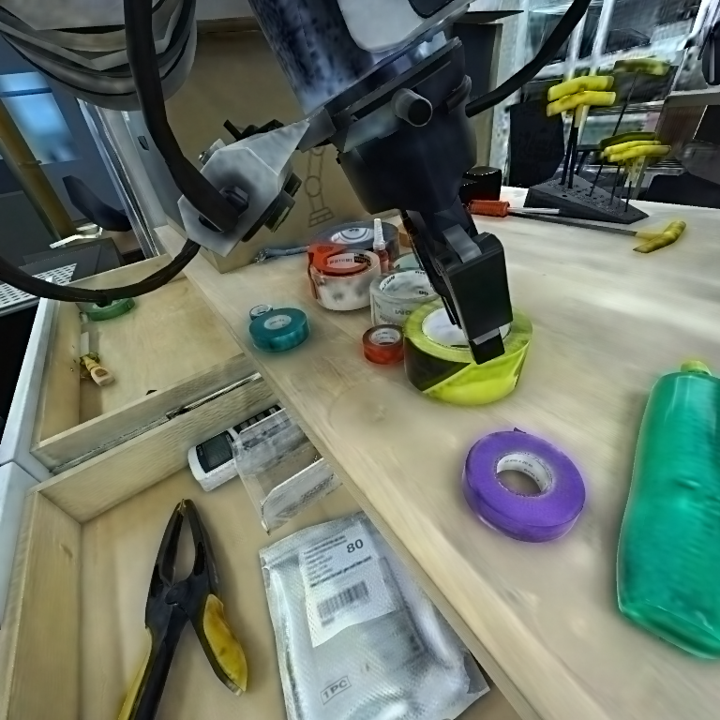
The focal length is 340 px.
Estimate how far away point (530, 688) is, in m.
0.16
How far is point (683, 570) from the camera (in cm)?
16.2
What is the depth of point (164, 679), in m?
0.28
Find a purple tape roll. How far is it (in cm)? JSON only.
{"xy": [500, 450], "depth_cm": 23.9}
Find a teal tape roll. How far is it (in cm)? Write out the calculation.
Position in the image: (281, 325)
Edge pixels: (252, 339), (307, 321)
Apparent size = √((307 - 252)² + (339 - 321)²) = 58 px
True size ≈ 7.0 cm
Distance = focal length · true size / apparent size = 340 · 7.0 / 58 = 41.0 cm
